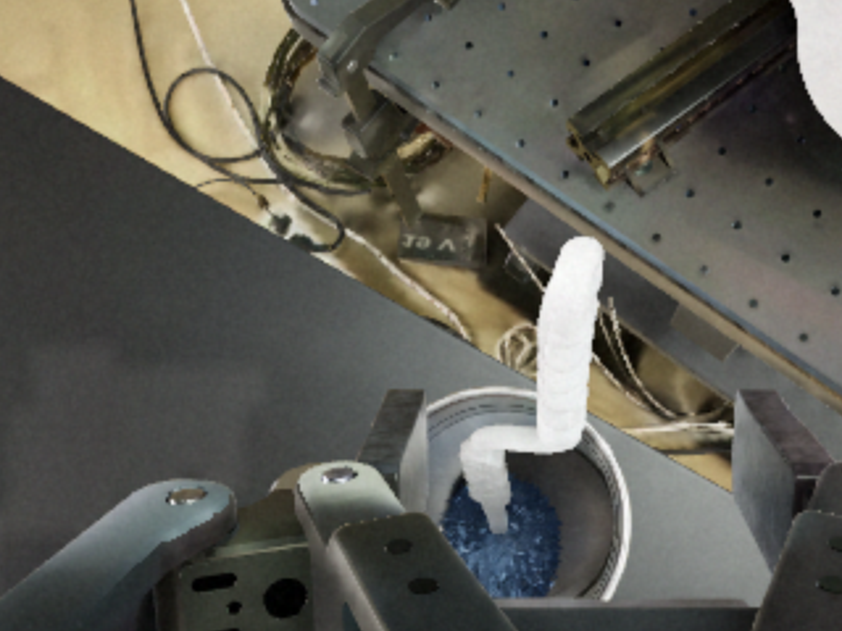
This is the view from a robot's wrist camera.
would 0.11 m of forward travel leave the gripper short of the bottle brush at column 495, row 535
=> Yes.
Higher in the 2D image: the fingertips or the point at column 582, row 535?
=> The fingertips.
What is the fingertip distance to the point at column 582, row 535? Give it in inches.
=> 13.6 in.
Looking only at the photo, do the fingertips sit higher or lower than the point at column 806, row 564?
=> Higher.
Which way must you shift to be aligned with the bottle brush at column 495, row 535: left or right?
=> Left.
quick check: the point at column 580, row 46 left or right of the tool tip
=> Right.
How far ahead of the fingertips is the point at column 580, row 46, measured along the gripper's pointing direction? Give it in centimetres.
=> 38.6 cm.
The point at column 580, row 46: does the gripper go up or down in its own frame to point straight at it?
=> Up.
